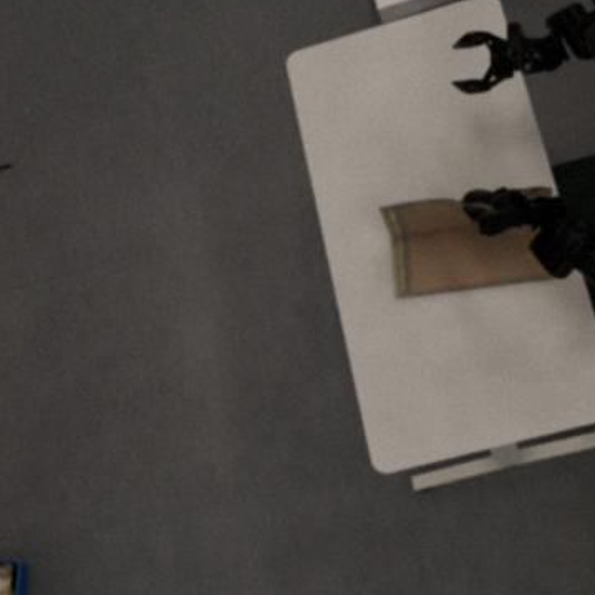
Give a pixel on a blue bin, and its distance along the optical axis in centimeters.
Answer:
[10, 579], 348.2 centimeters

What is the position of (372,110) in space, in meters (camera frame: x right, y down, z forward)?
(0.198, -0.497, 2.842)

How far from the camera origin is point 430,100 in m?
2.808

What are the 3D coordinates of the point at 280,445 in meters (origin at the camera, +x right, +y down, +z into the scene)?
(-0.053, 0.476, 3.459)

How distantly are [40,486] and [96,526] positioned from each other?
0.835 feet

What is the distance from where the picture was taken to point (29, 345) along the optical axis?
3812 millimetres

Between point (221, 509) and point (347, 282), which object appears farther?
point (221, 509)

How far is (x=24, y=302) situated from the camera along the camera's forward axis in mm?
3870

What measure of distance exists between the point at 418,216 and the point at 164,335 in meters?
1.357

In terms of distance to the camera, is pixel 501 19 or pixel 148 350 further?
pixel 148 350

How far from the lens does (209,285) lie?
12.127ft

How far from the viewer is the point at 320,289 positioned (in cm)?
358.4

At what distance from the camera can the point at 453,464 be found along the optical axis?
129.65 inches

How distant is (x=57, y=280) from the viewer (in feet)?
12.667

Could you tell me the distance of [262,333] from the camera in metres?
3.591

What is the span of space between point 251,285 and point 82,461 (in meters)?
0.818

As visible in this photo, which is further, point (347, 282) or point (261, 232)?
point (261, 232)

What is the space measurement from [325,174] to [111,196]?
132.0cm
